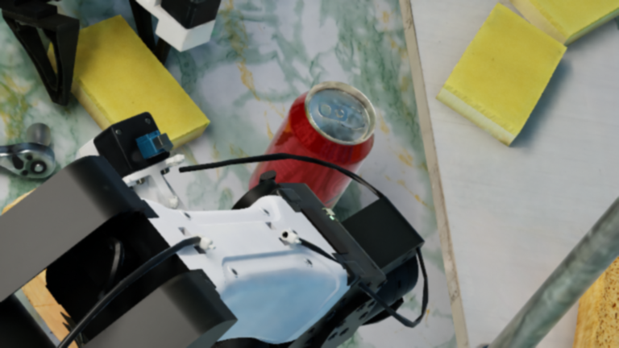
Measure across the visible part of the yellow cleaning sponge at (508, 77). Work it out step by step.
Real span ≈ 6.8 cm
Edges: (466, 49), (539, 98)
Span in pixels = √((539 - 466)² + (98 - 49)²) = 88 px
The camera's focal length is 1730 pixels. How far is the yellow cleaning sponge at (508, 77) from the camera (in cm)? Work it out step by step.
Distance from the camera = focal length × real span / span in pixels = 1730 × 6.8 / 88 = 133.7 cm
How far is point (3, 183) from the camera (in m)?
1.220
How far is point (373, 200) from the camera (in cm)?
133.9
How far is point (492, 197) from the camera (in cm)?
129.4
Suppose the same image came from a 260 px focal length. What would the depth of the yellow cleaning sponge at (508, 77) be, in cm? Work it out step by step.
Distance from the camera = focal length × real span / span in pixels = 260 × 6.8 / 88 = 20.1 cm
